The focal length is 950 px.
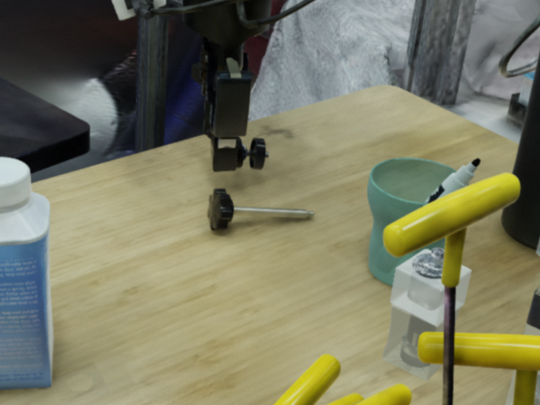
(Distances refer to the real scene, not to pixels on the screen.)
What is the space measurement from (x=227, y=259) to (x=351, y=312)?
0.375 ft

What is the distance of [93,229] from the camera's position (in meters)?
0.796

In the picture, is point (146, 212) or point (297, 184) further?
point (297, 184)

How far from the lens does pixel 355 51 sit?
121.2 centimetres

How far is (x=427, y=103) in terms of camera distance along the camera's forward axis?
3.536 feet

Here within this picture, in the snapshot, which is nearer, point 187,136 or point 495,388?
point 495,388

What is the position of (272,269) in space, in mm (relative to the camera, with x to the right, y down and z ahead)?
(2, 53, 763)

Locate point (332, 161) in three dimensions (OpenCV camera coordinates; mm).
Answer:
(60, -40, 938)

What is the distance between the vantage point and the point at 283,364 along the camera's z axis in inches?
25.96

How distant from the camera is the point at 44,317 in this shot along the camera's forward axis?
1.946ft

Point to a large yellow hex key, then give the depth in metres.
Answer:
[514, 352], 0.450 metres

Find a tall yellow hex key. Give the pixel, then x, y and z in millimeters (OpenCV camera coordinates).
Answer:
[409, 233], at (57, 13, 391)

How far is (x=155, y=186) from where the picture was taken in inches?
34.17

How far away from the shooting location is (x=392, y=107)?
1061 mm

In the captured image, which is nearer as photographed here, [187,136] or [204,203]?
[204,203]

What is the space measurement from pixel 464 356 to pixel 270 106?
1.016 meters

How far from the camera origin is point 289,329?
0.696 metres

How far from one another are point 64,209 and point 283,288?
0.213 m

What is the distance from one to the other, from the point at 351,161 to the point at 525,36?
8.31 inches
